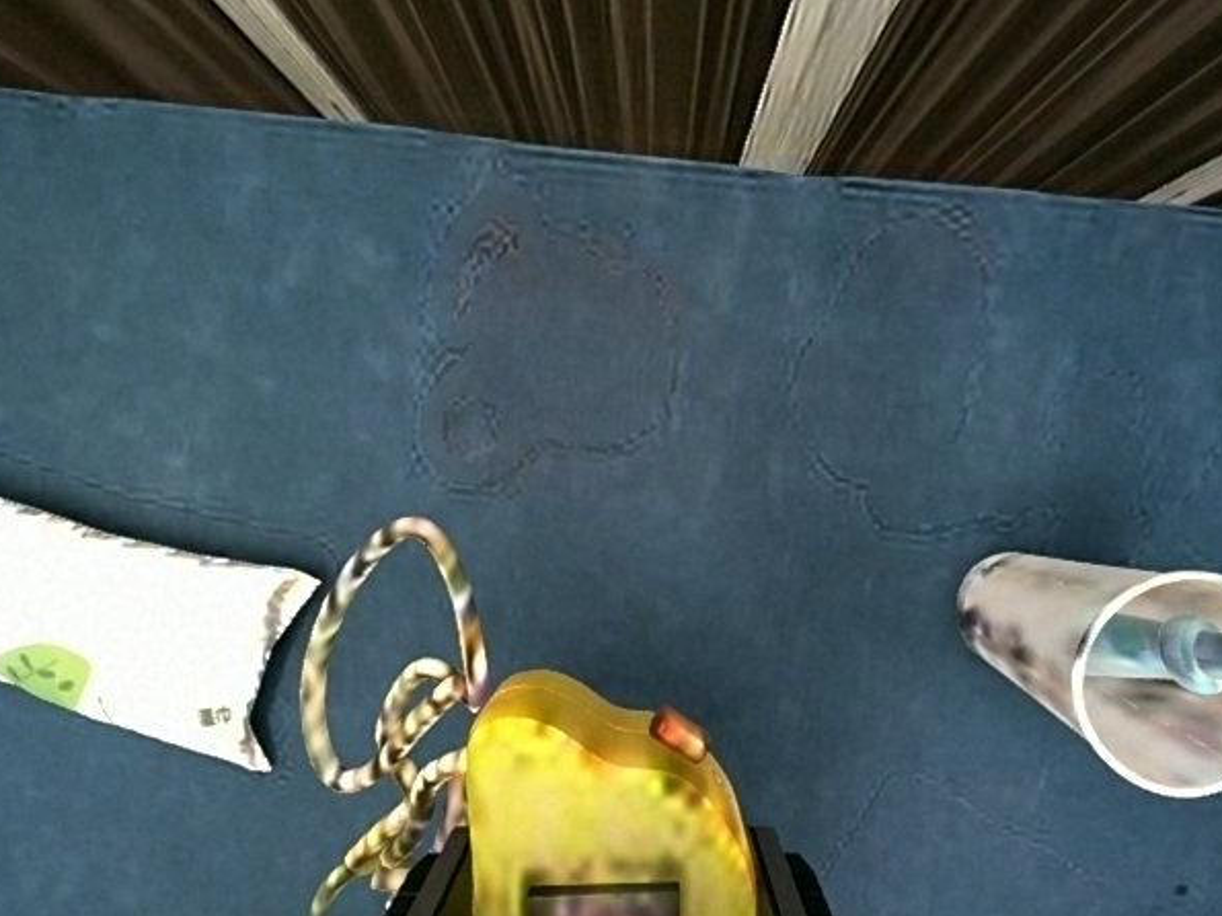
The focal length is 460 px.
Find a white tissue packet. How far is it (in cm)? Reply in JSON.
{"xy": [77, 606], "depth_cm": 20.8}
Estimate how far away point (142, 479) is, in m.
0.238
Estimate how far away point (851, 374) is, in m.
0.235
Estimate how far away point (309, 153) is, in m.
0.233
